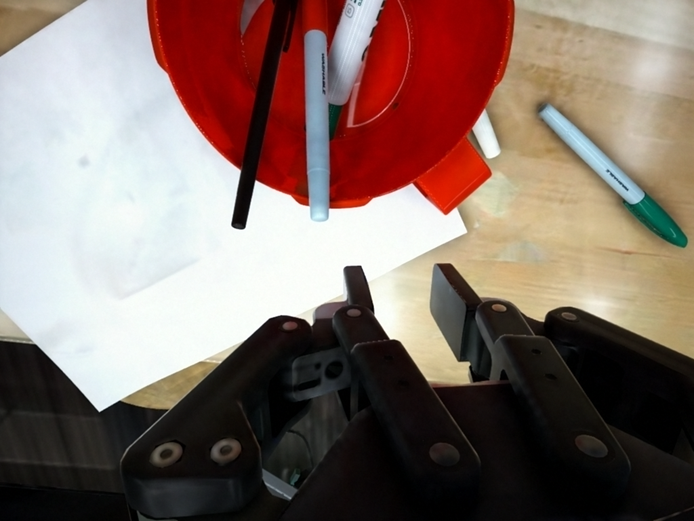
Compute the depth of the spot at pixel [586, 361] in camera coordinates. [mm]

approx. 126 mm

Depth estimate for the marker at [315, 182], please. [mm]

approx. 180 mm

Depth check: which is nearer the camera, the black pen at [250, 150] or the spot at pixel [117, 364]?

the black pen at [250, 150]

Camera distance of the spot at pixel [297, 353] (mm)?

approx. 110 mm

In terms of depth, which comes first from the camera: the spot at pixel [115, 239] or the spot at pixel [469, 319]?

the spot at pixel [469, 319]

